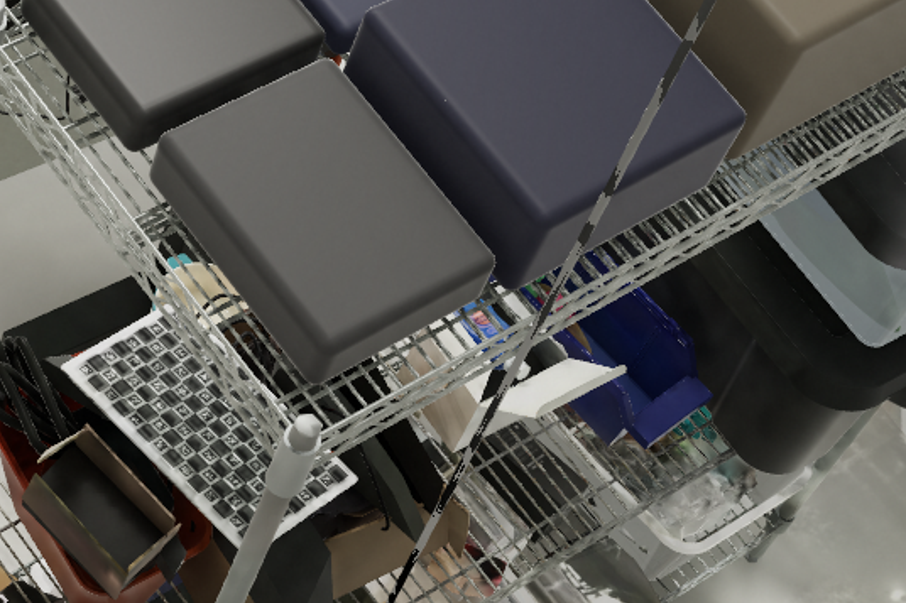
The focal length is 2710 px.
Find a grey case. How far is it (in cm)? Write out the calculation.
Location: (305, 198)
Edges: (231, 101), (412, 334)
Span in the image = √((412 − 231)² + (334 − 101)²) = 295 px
Physical span ≈ 26.6 cm
Depth = focal length × physical span / span in the image = 2710 × 26.6 / 295 = 244.4 cm
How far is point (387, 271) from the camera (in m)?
2.360
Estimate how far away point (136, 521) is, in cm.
290.8
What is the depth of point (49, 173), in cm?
437.2
